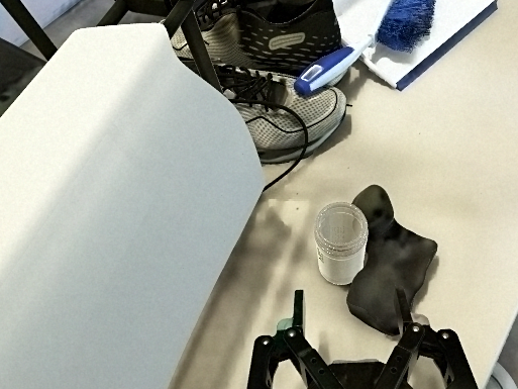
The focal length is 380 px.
Can you estimate how wide the clear bottle actually is, in mm? Tell me briefly. Maybe 44 millimeters.
Could you work out the distance between the blue hand brush at [395, 18] and the black wire rack at [176, 14], in mm? Tell me briefly. 371 millimeters or so.
Distance from camera: which is greater, the clear bottle or the black wire rack at [176, 14]? Tell me briefly. The farther one is the clear bottle.
